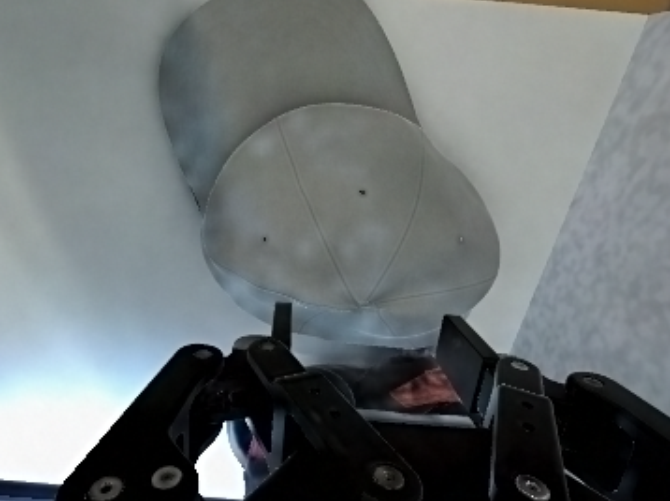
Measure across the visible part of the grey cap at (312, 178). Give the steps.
Actual span: about 25.1 cm
Endpoints: (208, 0), (412, 349)
Apparent span = sqrt((412 - 208)^2 + (349 - 0)^2) = 404 px
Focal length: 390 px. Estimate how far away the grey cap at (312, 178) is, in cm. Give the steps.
Distance from the camera = focal length * actual span / apparent span = 390 * 25.1 / 404 = 24.2 cm
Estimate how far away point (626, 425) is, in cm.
9.9
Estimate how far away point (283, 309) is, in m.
0.153
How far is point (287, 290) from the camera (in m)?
0.210
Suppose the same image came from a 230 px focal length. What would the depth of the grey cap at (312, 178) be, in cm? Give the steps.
Distance from the camera = focal length * actual span / apparent span = 230 * 25.1 / 404 = 14.3 cm
